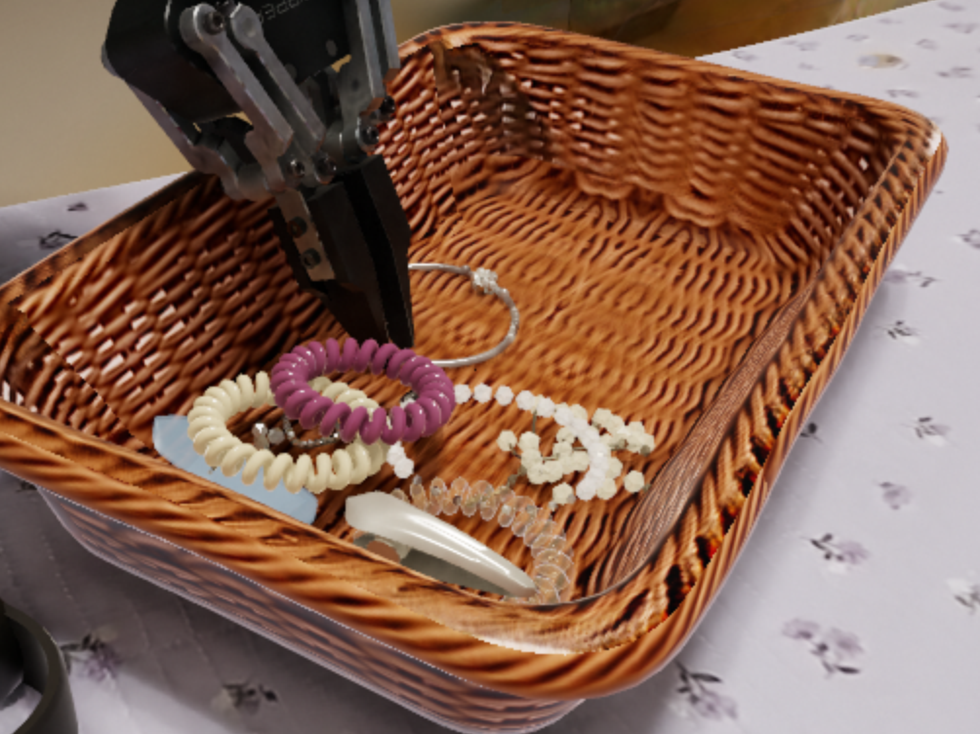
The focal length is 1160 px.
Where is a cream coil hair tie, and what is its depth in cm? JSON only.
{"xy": [223, 407], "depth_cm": 31.8}
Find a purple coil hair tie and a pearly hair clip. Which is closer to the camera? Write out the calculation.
Purple coil hair tie: at (295, 367), depth ≈ 31.7 cm
Pearly hair clip: at (424, 531), depth ≈ 27.4 cm
Comparison: 27.4 < 31.7
Closer: pearly hair clip
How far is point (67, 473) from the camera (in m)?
0.25
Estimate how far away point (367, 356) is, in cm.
33.3
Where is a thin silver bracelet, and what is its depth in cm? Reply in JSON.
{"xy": [481, 278], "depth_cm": 40.2}
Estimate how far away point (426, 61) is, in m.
0.43
